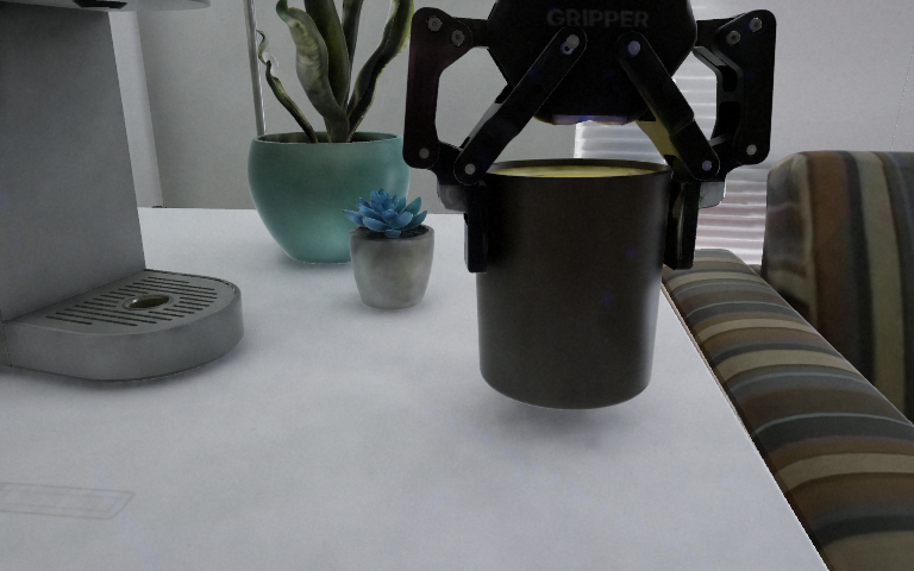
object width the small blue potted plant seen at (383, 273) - 6 cm
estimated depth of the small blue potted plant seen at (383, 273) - 45 cm
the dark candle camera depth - 26 cm
